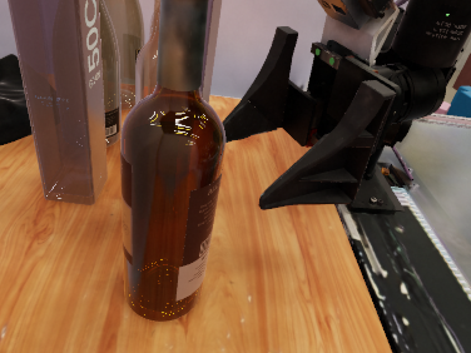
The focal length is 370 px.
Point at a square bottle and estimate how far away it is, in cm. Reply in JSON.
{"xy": [69, 147], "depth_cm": 39.7}
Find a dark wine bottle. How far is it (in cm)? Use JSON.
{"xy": [191, 130], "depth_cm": 23.7}
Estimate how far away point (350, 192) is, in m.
0.30
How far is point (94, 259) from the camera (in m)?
0.39
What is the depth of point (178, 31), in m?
0.21
